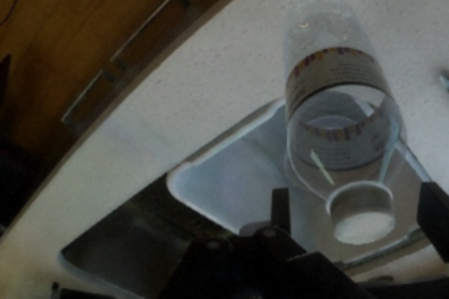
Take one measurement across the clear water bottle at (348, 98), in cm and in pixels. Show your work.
True size ≈ 5.9 cm
Edges: (285, 115), (390, 87)
Size in pixels = √((390 - 285)² + (115 - 87)²) = 109 px
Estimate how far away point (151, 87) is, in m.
0.341
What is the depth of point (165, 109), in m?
0.361
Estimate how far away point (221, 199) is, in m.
0.589
